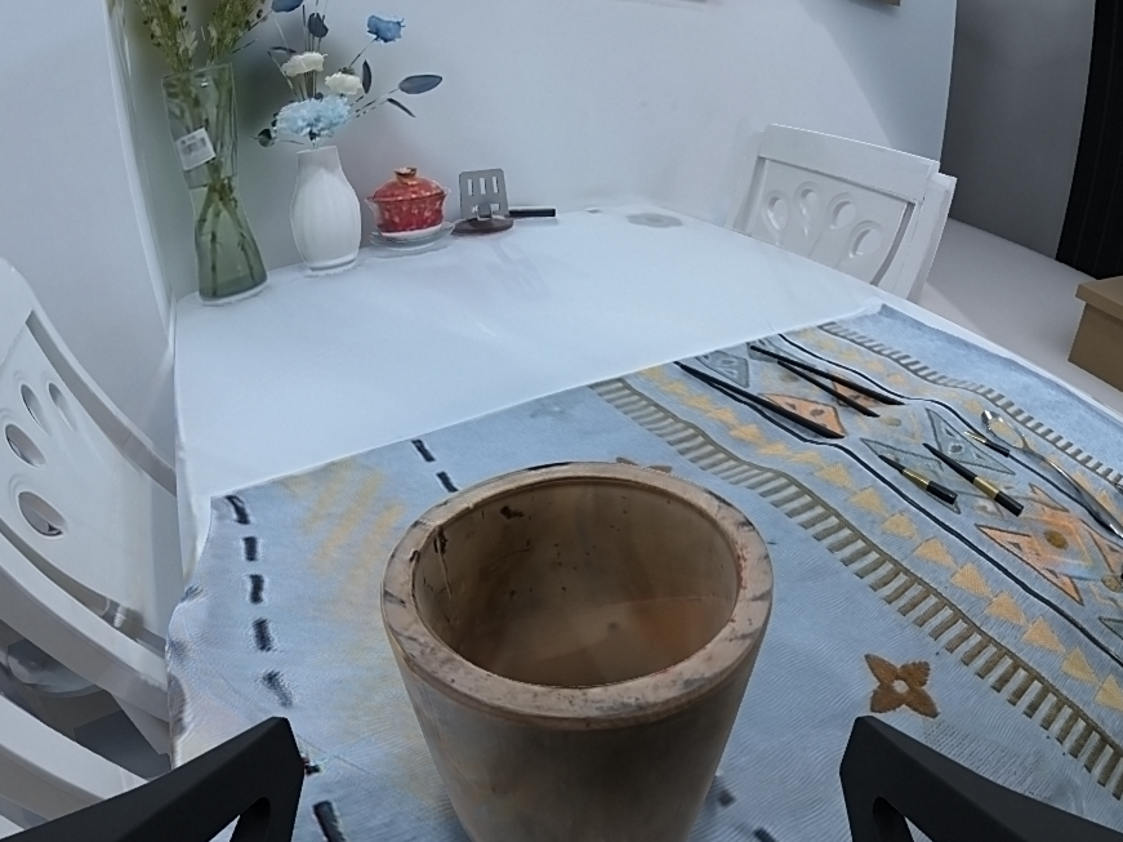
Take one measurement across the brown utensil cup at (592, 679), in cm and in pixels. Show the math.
Actual size ≈ 8.8 cm
Edges: (380, 605), (732, 728)
Size in the image = √((732 − 380)² + (728 − 605)²) = 373 px
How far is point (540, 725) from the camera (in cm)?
12.5
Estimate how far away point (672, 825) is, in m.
0.167
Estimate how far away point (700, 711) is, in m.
0.128
